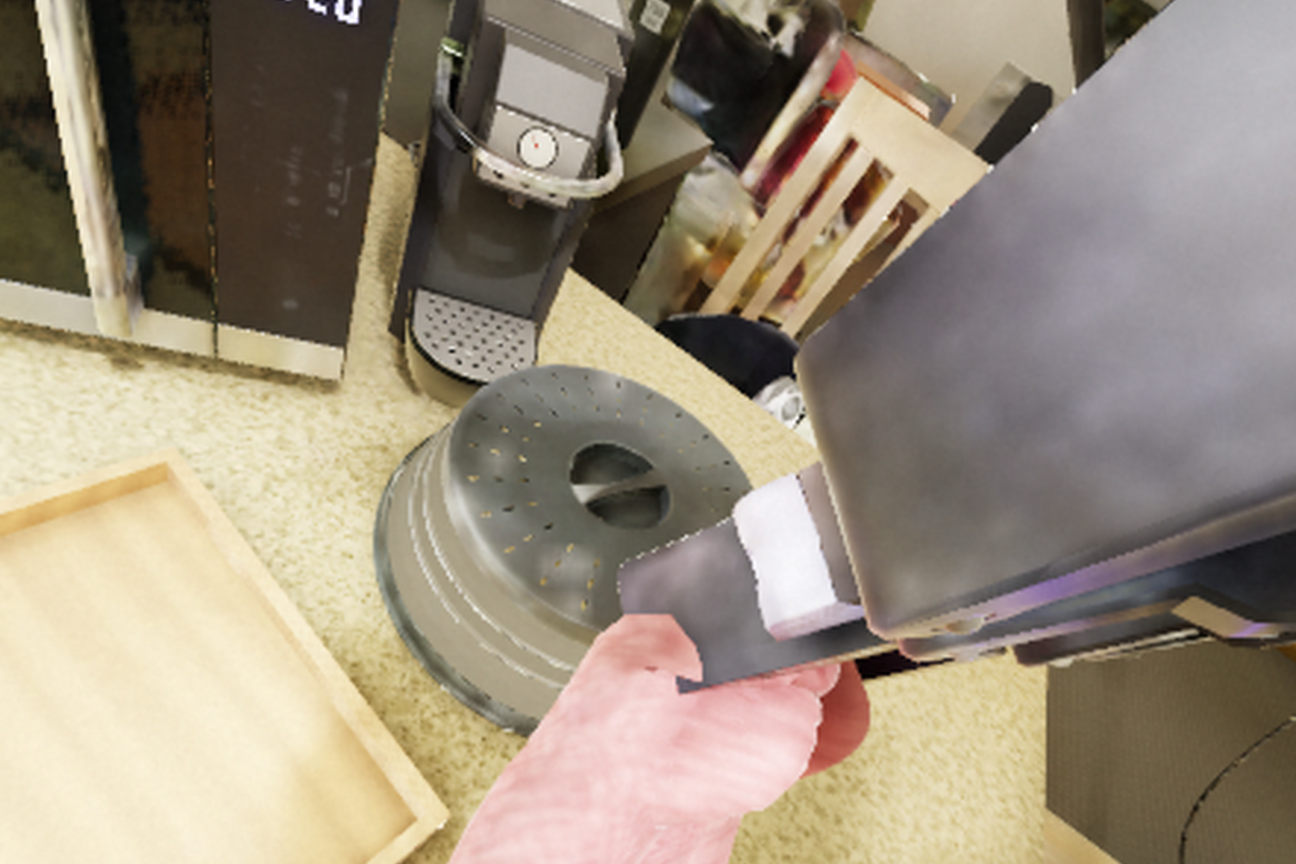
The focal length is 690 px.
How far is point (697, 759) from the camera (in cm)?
9.0
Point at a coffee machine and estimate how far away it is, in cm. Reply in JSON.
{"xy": [483, 157], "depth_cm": 36.9}
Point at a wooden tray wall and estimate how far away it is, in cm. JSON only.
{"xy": [409, 783], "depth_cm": 32.5}
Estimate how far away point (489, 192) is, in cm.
43.7
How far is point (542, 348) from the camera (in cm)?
59.8
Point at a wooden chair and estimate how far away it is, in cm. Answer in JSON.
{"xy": [930, 154], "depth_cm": 89.4}
